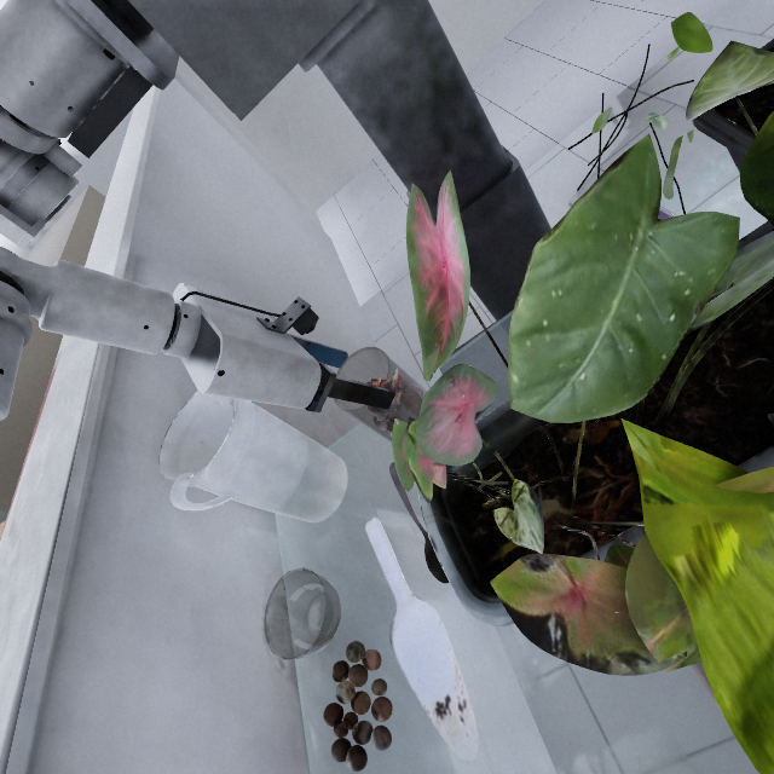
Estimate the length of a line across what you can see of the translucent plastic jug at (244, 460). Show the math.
True size ≈ 25.1 cm
Opposite edges: (162, 443), (348, 483)
Size in the image = sqrt((348 - 162)^2 + (483 - 443)^2) = 190 px
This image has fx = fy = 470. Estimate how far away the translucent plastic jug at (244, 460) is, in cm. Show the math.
Depth = focal length * true size / size in the image = 470 * 25.1 / 190 = 62.1 cm
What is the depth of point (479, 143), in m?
0.570
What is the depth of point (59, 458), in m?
0.535
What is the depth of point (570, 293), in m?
0.234
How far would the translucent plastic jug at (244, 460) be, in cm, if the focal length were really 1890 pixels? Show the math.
Depth = focal length * true size / size in the image = 1890 * 25.1 / 190 = 249.7 cm
